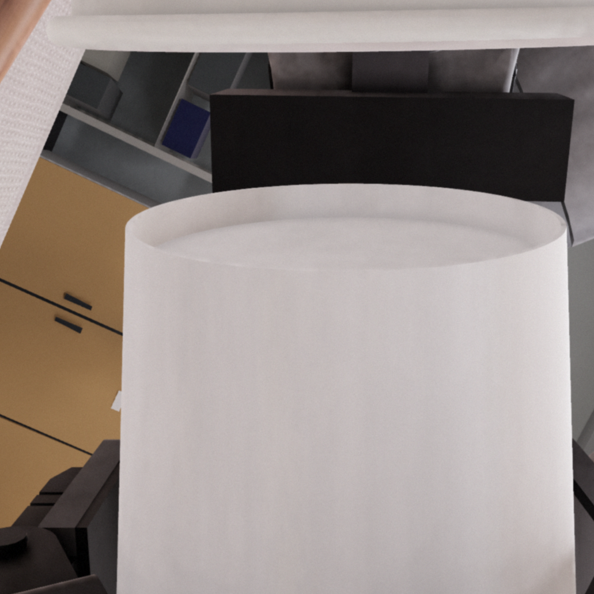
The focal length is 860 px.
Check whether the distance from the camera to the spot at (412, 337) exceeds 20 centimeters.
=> no
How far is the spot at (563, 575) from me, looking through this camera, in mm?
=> It's 100 millimeters away.
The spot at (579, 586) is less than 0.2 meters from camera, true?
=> yes
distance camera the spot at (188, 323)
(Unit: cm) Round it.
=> Its depth is about 9 centimeters.
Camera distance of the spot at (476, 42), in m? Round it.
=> 0.07 meters.
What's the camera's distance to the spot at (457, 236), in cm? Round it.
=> It's 12 centimeters away.
